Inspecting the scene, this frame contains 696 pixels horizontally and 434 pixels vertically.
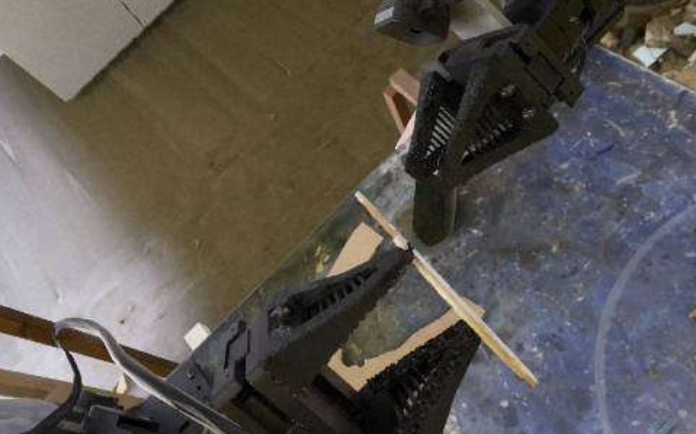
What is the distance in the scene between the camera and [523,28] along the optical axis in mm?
338

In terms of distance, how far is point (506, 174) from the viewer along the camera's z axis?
1.946ft

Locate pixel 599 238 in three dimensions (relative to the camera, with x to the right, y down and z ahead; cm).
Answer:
(24.1, 2.1, 53.4)

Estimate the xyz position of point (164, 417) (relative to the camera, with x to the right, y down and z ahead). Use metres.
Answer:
(-0.192, 0.210, 0.570)

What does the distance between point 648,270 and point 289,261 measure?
0.364 m

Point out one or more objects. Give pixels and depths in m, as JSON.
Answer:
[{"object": "tan heart cutout", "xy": [529, 378], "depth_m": 0.256}]

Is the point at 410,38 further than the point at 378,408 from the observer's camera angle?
Yes

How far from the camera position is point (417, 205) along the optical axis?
0.591 metres

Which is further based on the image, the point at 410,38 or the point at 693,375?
the point at 693,375

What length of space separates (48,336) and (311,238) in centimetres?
71.9

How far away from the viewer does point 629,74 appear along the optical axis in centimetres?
59.6

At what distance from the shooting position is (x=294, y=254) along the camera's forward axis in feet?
2.088

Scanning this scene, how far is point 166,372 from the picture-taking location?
1398 millimetres

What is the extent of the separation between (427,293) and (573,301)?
0.137 meters

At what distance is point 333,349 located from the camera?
0.230 m

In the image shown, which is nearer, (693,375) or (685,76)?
(693,375)

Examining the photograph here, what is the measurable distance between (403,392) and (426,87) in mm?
229

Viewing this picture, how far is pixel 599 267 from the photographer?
52.2cm
